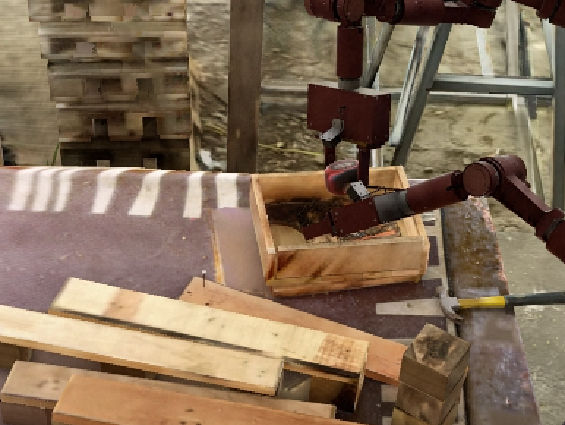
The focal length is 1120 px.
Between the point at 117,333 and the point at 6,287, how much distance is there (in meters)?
0.325

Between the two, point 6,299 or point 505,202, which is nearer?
point 505,202

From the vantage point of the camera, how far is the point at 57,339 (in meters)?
1.929

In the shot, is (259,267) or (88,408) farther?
(259,267)

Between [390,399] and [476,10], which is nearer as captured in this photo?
[390,399]

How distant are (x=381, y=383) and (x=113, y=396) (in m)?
0.513

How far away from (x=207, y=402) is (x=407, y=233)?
69.9cm

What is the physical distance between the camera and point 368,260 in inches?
85.18

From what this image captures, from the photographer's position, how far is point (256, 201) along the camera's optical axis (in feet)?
7.318

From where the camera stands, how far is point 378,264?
2175 mm

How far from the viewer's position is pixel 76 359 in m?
2.022

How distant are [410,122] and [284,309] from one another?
134.8 cm

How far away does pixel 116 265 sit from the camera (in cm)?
221.5

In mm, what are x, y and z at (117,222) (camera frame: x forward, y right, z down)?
(2316, -338, 20)

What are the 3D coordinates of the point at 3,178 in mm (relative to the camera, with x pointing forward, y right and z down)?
(2407, -592, -73)

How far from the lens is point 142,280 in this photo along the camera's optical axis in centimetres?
218.7

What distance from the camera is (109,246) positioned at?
7.403 ft
